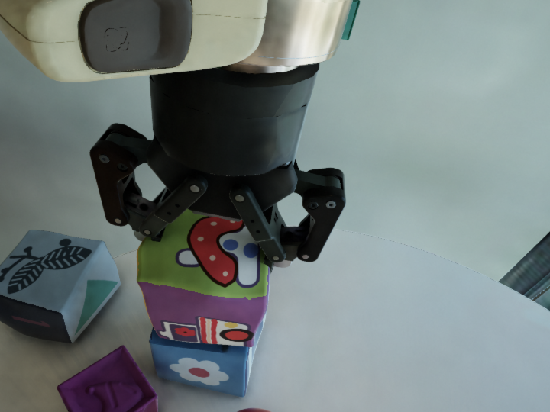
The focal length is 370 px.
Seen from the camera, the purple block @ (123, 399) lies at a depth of 28.0cm.
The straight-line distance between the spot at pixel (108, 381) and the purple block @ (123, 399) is 2.0cm.
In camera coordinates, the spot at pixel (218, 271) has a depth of 23.7cm.
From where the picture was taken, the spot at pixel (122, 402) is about 27.8cm away.
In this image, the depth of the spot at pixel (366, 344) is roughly 40.8cm.
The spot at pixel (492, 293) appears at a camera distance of 49.6cm.
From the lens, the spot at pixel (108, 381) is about 28.9cm away.
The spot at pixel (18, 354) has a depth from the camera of 33.7cm.
